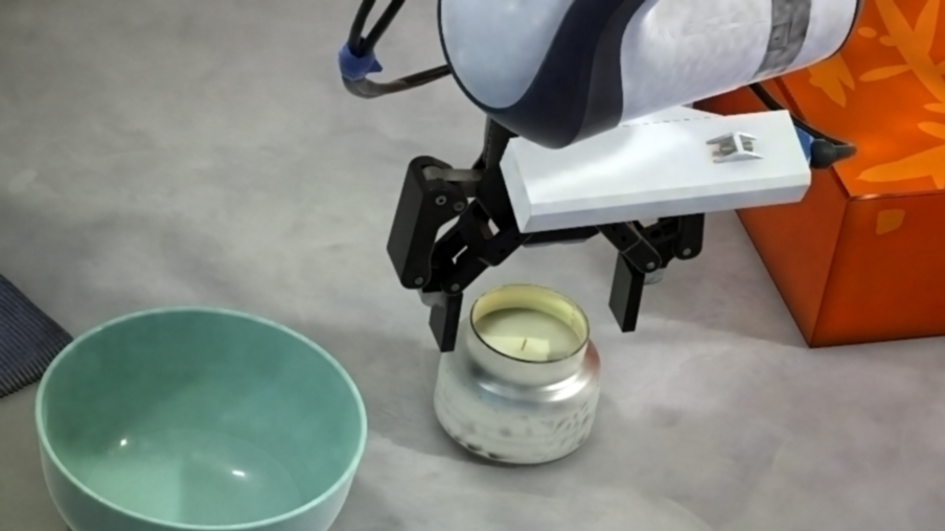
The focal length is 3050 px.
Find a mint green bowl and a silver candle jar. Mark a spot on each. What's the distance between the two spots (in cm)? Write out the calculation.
Mint green bowl: pixel (167, 395), depth ≈ 145.5 cm
Silver candle jar: pixel (497, 366), depth ≈ 147.2 cm
Gap across the image ≈ 15.7 cm
Depth gap = 147.2 − 145.5 = 1.7 cm
Straight-line distance = √(gap across the image² + depth gap²) = √(15.7² + 1.7²) = 15.8 cm
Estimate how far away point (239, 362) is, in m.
1.453
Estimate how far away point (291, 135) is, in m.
1.676
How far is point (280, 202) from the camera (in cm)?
162.9
